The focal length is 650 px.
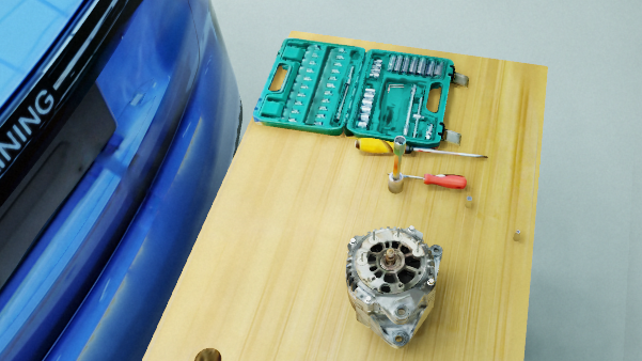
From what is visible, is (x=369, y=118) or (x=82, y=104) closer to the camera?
(x=82, y=104)

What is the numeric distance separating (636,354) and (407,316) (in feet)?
3.982

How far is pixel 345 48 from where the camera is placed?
1.469 metres

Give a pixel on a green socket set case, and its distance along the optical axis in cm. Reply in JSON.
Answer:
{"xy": [301, 90], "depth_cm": 140.2}

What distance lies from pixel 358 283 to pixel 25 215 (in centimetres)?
52.3

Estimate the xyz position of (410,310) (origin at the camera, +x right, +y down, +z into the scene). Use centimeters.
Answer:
(13.3, 19.0, 95.8)

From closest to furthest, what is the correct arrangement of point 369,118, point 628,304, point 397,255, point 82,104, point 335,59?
point 397,255
point 82,104
point 369,118
point 335,59
point 628,304

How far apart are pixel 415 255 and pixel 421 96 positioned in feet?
1.513

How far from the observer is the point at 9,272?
3.482 ft

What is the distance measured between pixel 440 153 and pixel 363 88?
0.780 feet

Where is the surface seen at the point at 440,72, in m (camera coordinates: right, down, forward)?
(0.261, -0.236, 1.395)

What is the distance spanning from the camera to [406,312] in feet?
3.112

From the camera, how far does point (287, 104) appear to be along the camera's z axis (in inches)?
54.75

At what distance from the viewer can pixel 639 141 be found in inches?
89.29

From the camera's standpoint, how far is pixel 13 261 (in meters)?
1.063

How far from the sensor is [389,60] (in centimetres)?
145.0

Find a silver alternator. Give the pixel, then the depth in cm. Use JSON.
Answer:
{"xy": [388, 267], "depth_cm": 100.9}

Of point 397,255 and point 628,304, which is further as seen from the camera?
point 628,304

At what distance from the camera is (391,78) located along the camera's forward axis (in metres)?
1.404
